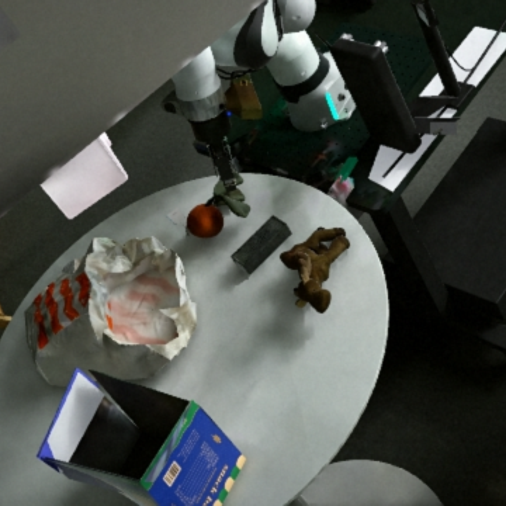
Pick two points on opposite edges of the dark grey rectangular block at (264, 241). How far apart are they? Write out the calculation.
Actual span ≈ 13.1 cm
Opposite edges: (239, 267), (284, 222)
Apparent span = sqrt((284 - 239)^2 + (267 - 222)^2) = 64 px
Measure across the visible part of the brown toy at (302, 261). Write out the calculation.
Actual span ≈ 10.3 cm
Opposite edges: (281, 254), (330, 271)
Apparent span = sqrt((330 - 281)^2 + (271 - 254)^2) = 52 px
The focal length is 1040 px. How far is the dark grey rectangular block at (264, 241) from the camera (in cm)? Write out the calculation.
Distance from the camera = focal length * actual span / apparent span = 1040 * 13.1 / 64 = 212.9 cm
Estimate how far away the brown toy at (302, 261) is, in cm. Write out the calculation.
Distance from the camera = focal length * actual span / apparent span = 1040 * 10.3 / 52 = 206.0 cm
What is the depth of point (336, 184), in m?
2.225
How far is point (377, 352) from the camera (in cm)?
186.2
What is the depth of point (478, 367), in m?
3.004
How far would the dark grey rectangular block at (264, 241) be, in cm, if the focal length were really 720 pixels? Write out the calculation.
Distance from the camera = focal length * actual span / apparent span = 720 * 13.1 / 64 = 147.4 cm
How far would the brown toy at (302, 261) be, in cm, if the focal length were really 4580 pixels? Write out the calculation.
Distance from the camera = focal length * actual span / apparent span = 4580 * 10.3 / 52 = 907.2 cm
